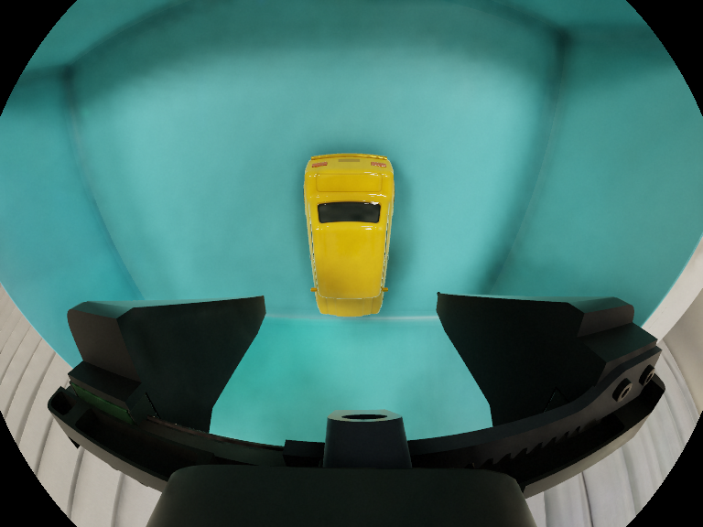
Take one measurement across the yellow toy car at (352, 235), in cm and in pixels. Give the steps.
True span ≈ 4.0 cm
Edges: (308, 235), (389, 235)
Span in the image = 389 - 308 = 81 px
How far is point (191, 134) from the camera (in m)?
0.113
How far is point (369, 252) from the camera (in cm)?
11.7
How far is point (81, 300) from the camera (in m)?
0.120
